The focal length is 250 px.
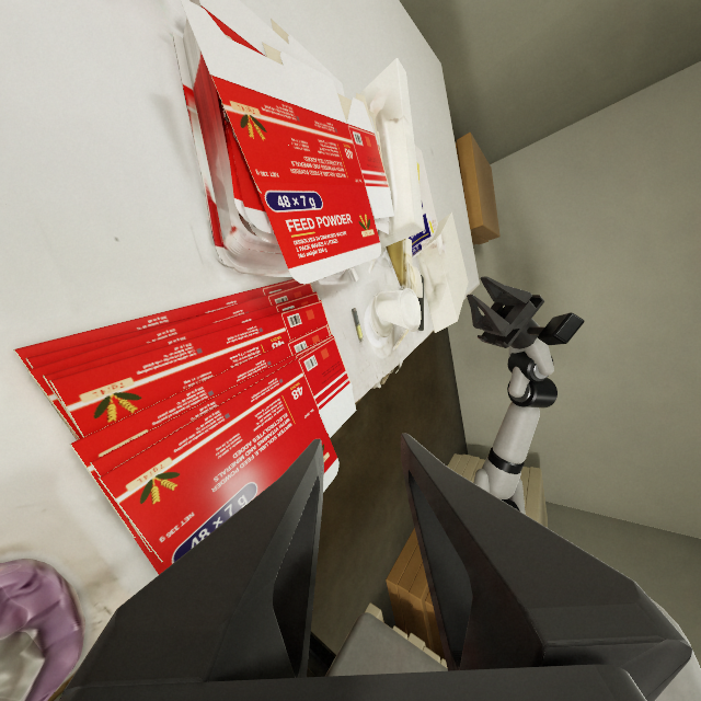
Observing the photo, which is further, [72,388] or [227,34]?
[227,34]

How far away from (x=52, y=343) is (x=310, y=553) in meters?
0.275

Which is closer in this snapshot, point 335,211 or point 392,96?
point 335,211

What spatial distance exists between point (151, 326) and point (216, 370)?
3.00 inches

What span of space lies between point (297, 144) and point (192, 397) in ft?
1.080

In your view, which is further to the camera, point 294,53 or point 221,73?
point 294,53

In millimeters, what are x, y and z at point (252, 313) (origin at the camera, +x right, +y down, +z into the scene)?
(-132, -49, 339)

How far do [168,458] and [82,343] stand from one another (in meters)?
0.128

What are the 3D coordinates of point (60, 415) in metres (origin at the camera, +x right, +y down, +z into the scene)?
(-0.240, 0.054, 0.209)

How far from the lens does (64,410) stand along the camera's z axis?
0.207 meters

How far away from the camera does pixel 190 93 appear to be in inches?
12.00

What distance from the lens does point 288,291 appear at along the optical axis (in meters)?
0.391

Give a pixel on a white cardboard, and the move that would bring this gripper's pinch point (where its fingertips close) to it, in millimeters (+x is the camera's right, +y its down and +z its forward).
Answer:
(440, 282), offset (276, -255, 672)

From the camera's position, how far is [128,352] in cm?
23.9

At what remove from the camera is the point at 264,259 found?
34.8cm

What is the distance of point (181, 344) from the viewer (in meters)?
0.270

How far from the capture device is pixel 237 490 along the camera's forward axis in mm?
295

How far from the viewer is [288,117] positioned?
30.9cm

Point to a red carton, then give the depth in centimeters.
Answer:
(144, 378), 24.4 centimeters
